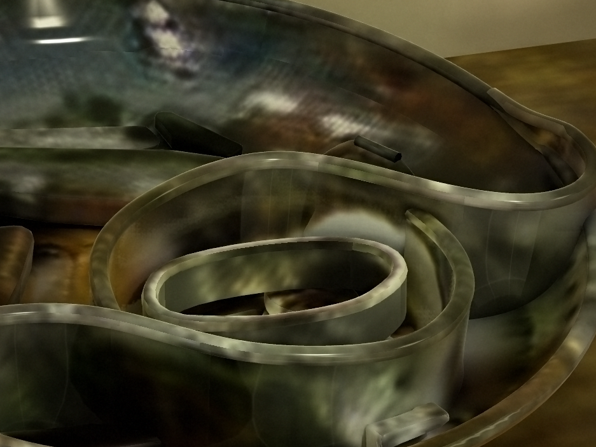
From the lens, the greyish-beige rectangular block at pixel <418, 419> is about 566 millimeters away.
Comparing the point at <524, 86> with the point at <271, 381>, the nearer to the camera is the point at <271, 381>.
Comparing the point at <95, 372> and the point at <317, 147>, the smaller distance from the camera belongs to the point at <95, 372>.
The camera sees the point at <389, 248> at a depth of 633 millimeters.
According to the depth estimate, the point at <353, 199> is 641 millimeters from the camera.
